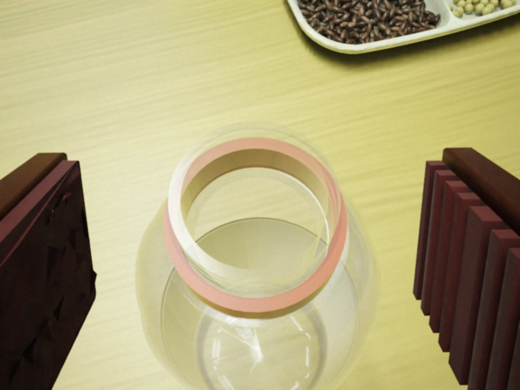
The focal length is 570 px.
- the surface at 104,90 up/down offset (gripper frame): Down: 33 mm.
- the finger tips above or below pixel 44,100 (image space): Below.
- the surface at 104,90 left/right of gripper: Left.
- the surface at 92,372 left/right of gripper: Left.
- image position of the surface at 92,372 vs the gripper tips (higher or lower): Lower.
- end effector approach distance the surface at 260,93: 275 mm.
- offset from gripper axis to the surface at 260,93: Right: 5 mm, down: 34 mm.
